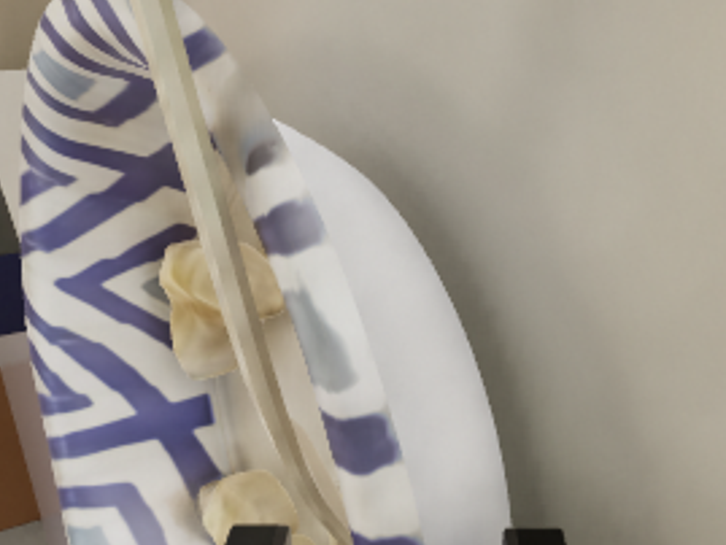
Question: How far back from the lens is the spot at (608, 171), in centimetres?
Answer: 9.9 cm, roughly.

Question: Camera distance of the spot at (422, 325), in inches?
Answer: Somewhere near 4.5 in.

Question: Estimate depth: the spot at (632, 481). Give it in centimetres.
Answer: Roughly 10.4 cm from the viewpoint.

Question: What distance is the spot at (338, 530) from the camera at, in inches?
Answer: The depth is 5.0 in.

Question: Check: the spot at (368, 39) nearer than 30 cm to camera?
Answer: Yes.

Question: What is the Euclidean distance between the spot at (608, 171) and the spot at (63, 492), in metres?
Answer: Around 0.152 m.

